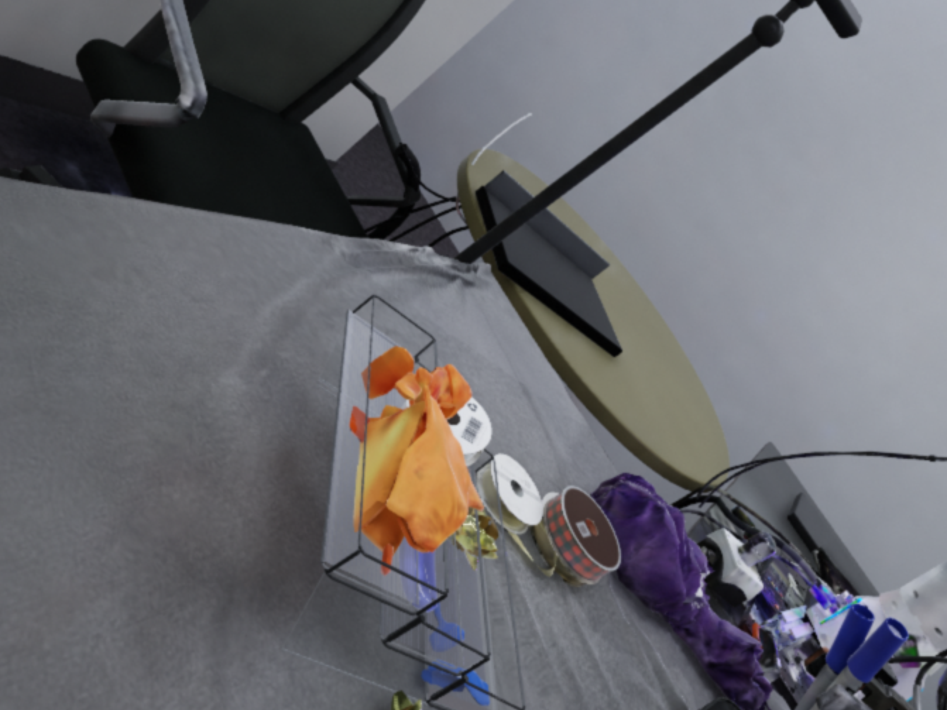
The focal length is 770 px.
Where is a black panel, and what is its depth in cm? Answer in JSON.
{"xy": [562, 266], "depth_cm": 156.3}
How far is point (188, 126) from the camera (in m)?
1.28
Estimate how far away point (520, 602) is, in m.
0.71
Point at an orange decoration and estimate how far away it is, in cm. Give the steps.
Pixel: (426, 477)
Edges: (420, 551), (430, 372)
Apparent size = sqrt((430 - 420)**2 + (551 - 372)**2) = 179 px
True size ~ 11.7 cm
Depth = focal length * true size / apparent size = 770 * 11.7 / 179 = 50.3 cm
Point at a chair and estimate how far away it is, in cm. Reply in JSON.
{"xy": [290, 20], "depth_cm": 142.8}
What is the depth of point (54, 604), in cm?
39.0
